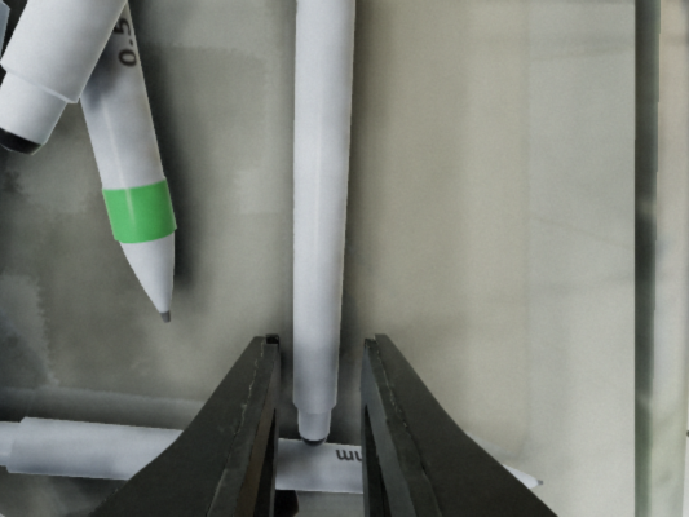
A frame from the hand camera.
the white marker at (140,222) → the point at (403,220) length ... 5.3 cm
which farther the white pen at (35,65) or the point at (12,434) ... The point at (12,434)
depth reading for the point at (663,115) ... 11.3 cm
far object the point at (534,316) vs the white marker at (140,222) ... The point at (534,316)
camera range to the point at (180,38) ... 7.9 cm
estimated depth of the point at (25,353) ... 8.6 cm
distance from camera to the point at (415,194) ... 10.2 cm
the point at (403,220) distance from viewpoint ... 10.3 cm
